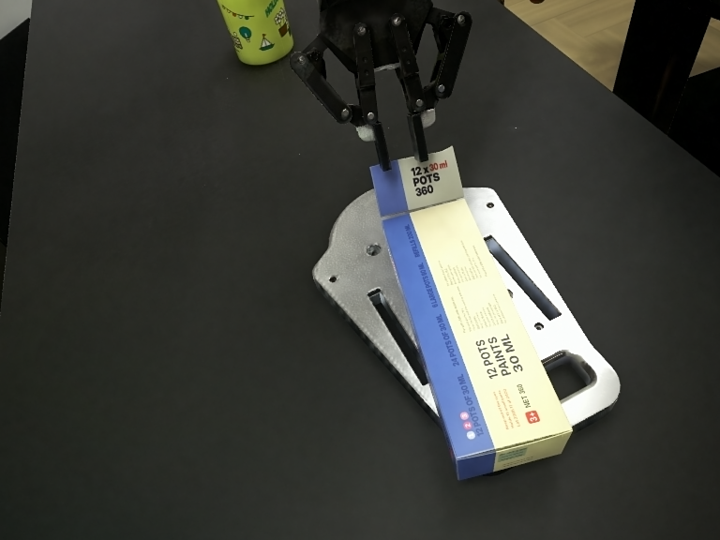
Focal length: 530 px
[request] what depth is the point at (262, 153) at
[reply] 25 inches from the camera.
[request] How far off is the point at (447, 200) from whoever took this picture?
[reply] Around 17 inches.
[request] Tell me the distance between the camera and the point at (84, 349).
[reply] I'd estimate 19 inches.
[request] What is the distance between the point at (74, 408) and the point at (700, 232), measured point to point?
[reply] Best guess: 22 inches.
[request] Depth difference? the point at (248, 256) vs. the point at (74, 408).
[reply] Something like 3 inches.
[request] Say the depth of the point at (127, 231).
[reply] Its depth is about 23 inches.
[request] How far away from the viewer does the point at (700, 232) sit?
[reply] Roughly 18 inches from the viewpoint.
